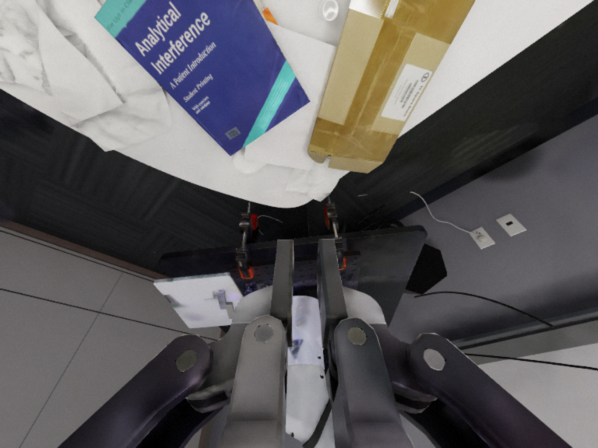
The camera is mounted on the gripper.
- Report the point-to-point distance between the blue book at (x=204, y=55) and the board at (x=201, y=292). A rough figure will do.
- Somewhere around 20 inches.
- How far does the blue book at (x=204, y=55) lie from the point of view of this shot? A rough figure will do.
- Close to 13 inches.
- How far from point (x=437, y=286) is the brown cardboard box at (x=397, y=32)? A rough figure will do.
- My estimate is 47 inches.
